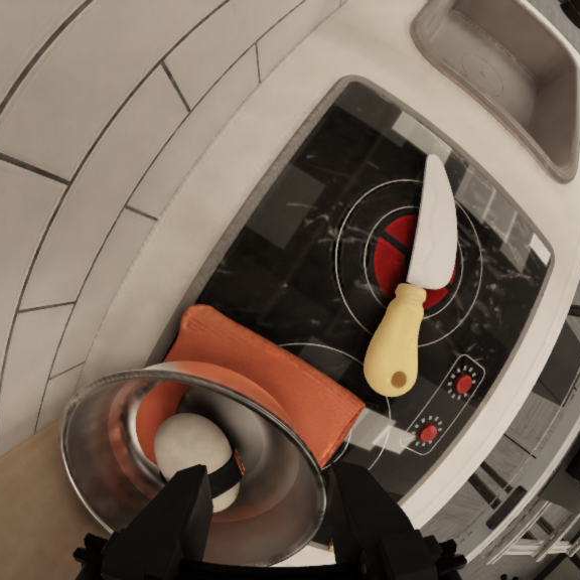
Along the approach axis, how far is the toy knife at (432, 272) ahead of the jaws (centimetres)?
about 5.5 centimetres
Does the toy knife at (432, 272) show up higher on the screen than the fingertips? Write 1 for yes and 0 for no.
1
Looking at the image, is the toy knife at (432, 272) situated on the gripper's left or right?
right
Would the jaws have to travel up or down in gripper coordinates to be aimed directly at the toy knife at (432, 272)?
up
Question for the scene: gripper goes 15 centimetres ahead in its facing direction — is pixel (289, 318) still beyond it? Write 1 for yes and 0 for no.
0
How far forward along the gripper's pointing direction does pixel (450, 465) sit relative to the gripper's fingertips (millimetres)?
about 67 millimetres
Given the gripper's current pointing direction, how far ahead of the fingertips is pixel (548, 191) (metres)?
about 0.066 metres
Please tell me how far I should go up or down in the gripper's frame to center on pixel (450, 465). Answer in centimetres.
down: 5.7 centimetres
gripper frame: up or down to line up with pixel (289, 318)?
up
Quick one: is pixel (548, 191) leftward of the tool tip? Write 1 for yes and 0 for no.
0
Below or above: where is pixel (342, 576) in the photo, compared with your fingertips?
below
